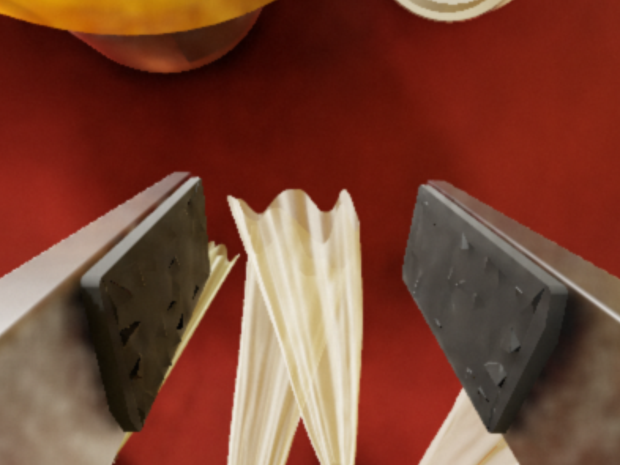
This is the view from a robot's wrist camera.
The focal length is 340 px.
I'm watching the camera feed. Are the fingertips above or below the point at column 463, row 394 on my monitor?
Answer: The fingertips appear above the point at column 463, row 394 in the photo.
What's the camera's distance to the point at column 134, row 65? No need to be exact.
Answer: 12 cm from the camera.
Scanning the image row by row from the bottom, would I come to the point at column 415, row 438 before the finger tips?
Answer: Yes.
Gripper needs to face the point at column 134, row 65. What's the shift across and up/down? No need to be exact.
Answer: Shift it 6 cm to the left and 4 cm up.
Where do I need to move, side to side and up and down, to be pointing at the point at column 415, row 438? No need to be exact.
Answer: 4 cm to the right and 10 cm down, then it's aligned.
